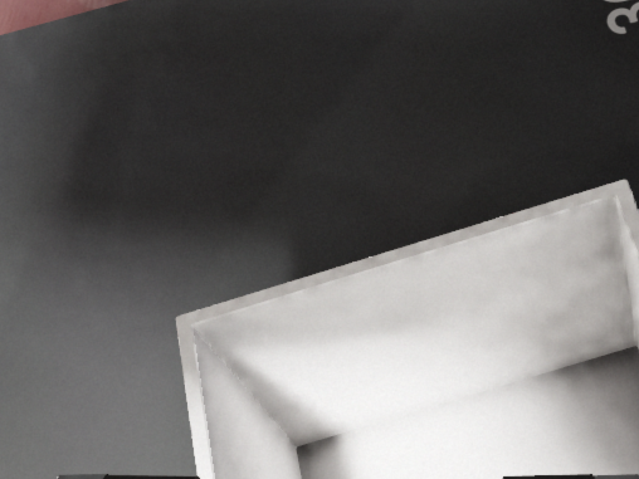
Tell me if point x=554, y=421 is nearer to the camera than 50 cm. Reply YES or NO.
YES
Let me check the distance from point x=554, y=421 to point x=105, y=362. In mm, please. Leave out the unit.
111
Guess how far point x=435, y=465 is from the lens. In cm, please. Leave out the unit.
26.5
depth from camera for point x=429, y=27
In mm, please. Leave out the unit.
331
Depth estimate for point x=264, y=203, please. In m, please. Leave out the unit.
0.316
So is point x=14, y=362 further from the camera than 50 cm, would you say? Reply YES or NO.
NO
